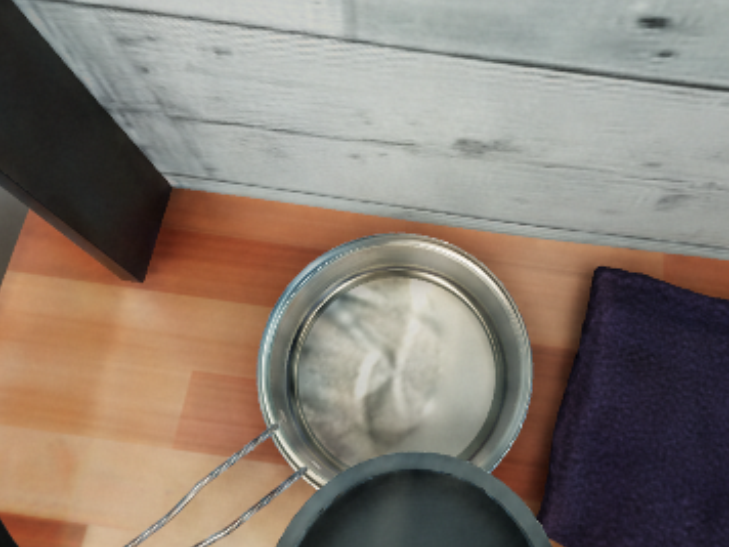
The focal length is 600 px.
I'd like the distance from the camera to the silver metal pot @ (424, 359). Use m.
~0.246 m

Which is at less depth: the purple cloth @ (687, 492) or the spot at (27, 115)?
The spot at (27, 115)

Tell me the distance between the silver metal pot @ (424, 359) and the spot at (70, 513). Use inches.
~5.6 in

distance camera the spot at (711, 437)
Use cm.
~22.2 cm

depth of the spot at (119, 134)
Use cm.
~22.7 cm

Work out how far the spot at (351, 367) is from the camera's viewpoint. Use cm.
~24.8 cm

